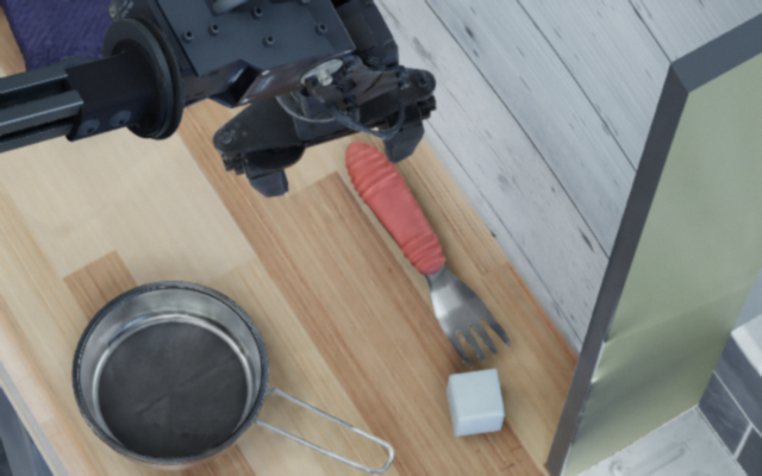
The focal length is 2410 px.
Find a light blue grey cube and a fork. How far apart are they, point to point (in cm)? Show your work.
Light blue grey cube: at (486, 401), depth: about 117.0 cm
Fork: at (392, 215), depth: about 121.8 cm
Gap in the image plane: about 10.1 cm
Depth gap = 121.8 - 117.0 = 4.8 cm
Total distance = sqrt(gap in the image plane^2 + depth gap^2) = sqrt(10.1^2 + 4.8^2) = 11.2 cm
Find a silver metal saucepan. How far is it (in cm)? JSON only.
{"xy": [211, 374], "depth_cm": 119.4}
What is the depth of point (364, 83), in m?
0.990
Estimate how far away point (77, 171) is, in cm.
123.8
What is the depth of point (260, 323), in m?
1.208
